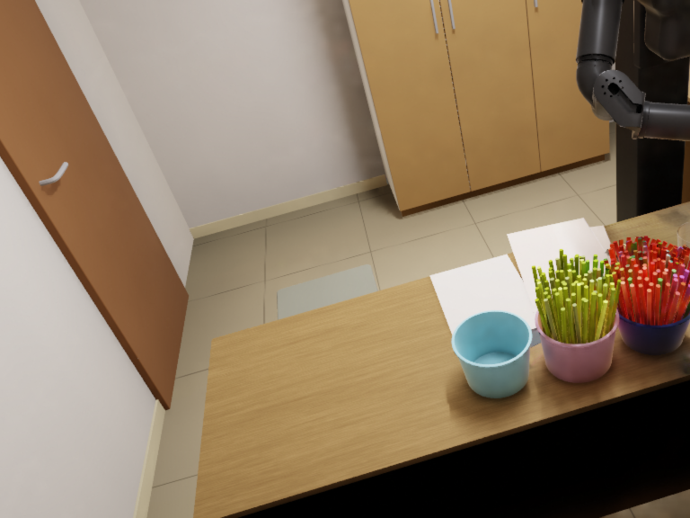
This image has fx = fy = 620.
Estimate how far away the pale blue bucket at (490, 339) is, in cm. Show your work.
Physical size ≈ 17.9 cm
Edges: (491, 310), (491, 398)
Size in pixels = 398 - 310 = 88 px
Distance from the camera = focal length · physical size / size in pixels = 620 · 17.9 / 88 = 126.1 cm
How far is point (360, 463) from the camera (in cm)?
117.5
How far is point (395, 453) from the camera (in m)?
1.18
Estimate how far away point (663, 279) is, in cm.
112.9
